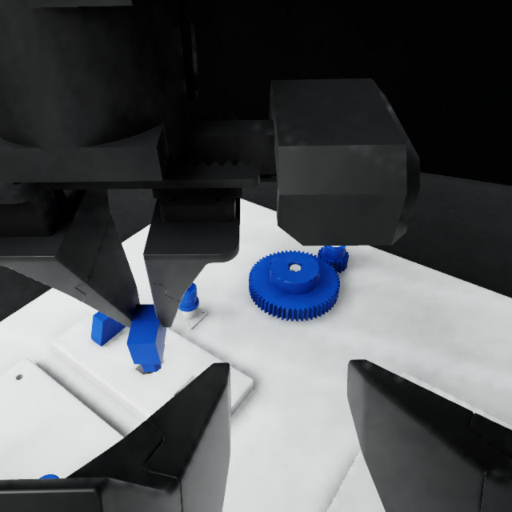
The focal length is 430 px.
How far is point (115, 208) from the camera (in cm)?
40.7
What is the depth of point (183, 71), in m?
0.122
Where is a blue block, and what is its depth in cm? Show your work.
Position in the image: (143, 321)
Edges: (142, 369), (150, 304)
Size in the image = sqrt((150 - 142)**2 + (369 - 304)**2) = 65 px
Real size ~ 3.0 cm
Depth = focal length * real size / size in the image = 430 * 3.0 / 65 = 19.8 cm
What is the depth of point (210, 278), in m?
0.318
